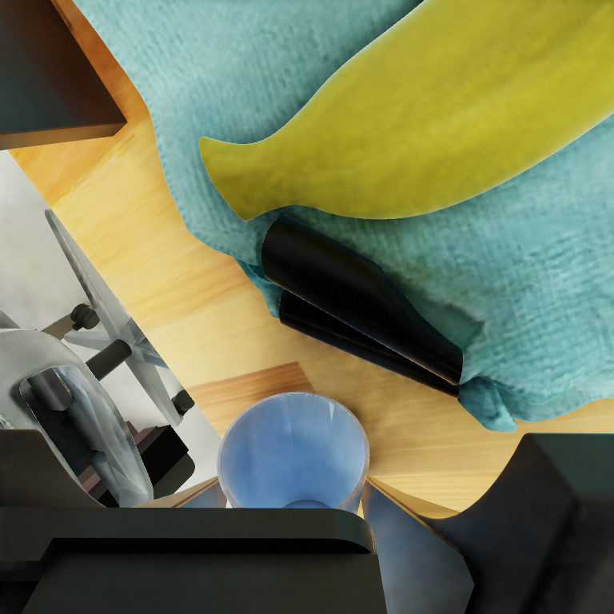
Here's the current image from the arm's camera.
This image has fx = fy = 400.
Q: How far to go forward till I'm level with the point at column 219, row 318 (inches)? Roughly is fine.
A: Around 1 in forward.
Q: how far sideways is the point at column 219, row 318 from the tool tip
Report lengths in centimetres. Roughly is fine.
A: 3 cm left to line up with the point at column 219, row 318.
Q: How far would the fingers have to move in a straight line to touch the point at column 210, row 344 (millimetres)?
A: Around 63 mm, I'd say.
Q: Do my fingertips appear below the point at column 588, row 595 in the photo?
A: No.
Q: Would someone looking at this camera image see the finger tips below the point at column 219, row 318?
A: Yes.
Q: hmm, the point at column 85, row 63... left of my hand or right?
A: Hmm, left.
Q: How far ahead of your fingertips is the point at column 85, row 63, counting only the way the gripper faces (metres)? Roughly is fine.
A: About 0.03 m, forward only.
